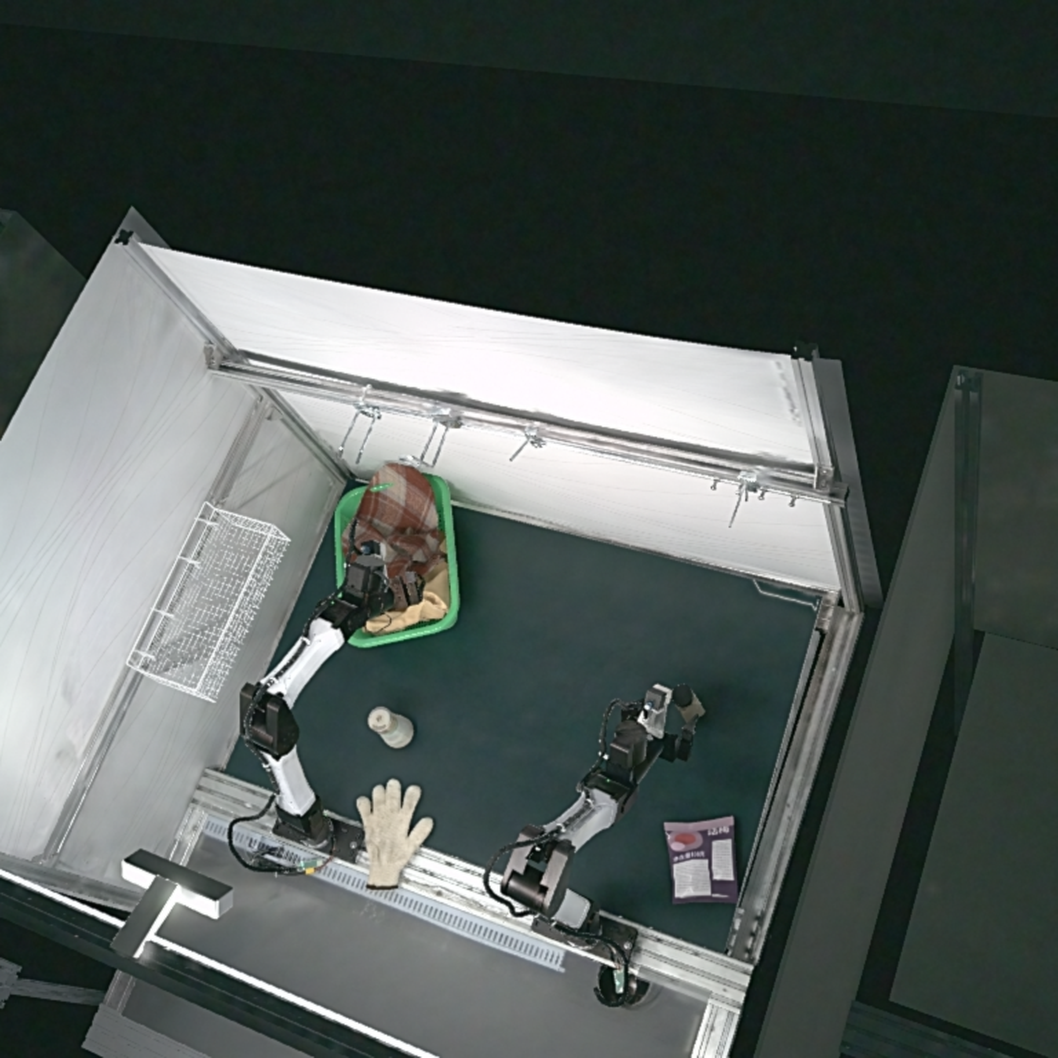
Question: how wide would u say the purple snack bag is
Answer in metres. Answer in a sentence.
Answer: My estimate is 0.12 m.

Question: Quick check: how far is the purple snack bag seen at (690, 875) from the white wire basket seen at (164, 681) in metres? Tell me briefly.
Answer: Around 1.07 m, point to point.

Question: Looking at this photo, what's the depth of the purple snack bag in metres? Answer in a sentence.
Answer: The camera is 2.43 m from the purple snack bag.

Question: So how far away from us is the white wire basket seen at (164, 681) in this picture in metres? Tell me briefly.
Answer: About 2.55 m.

